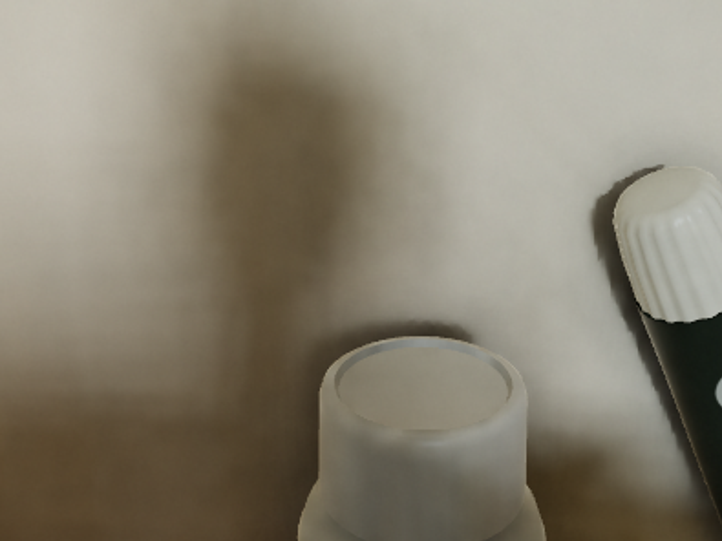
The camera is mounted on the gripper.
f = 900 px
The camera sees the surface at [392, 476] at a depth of 8.9 cm.
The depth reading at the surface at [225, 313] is 11.6 cm.
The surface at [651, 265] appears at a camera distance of 10.3 cm.
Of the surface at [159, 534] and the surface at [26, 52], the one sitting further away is the surface at [159, 534].
